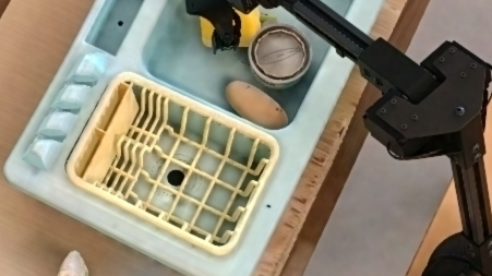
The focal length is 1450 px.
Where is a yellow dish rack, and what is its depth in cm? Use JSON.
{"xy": [118, 111], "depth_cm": 144.2}
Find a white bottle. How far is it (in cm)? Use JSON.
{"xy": [78, 271], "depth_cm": 140.0}
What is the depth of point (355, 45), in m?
1.237
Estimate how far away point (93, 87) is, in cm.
145.3
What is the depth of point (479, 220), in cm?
127.8
